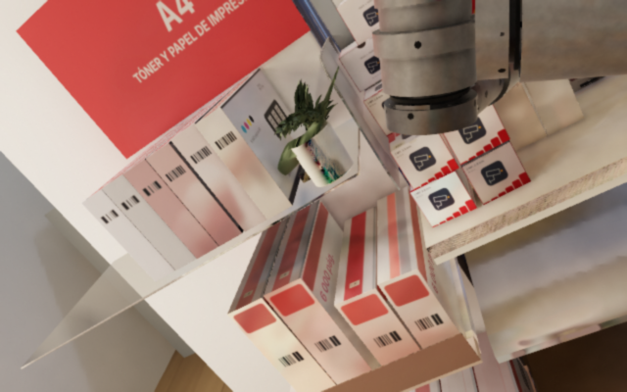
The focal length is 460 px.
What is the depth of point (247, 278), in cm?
113.5
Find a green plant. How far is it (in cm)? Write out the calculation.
Pixel: (323, 168)
Endpoints: (303, 85), (318, 187)
Size in the image = √((318 - 303)² + (187 - 85)²) = 103 px
Real size ≈ 19.0 cm
Distance = focal length × real size / size in the image = 460 × 19.0 / 103 = 84.9 cm
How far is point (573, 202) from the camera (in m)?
0.82
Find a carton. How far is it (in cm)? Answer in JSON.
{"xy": [193, 189], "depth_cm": 90.6}
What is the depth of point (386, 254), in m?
1.02
